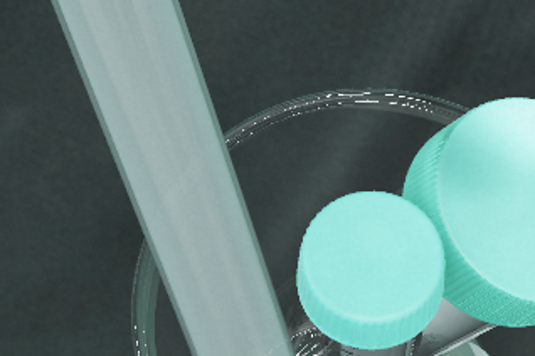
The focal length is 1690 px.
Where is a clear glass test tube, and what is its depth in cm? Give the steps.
Location: (224, 281)
Edge pixels: (102, 128), (208, 93)
Apparent size = √((208 - 102)² + (128 - 93)²) = 112 px
True size ≈ 1.6 cm
Distance = focal length × true size / apparent size = 1690 × 1.6 / 112 = 24.1 cm
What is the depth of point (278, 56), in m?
0.39
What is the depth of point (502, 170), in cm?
25.5
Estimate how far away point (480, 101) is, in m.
0.39
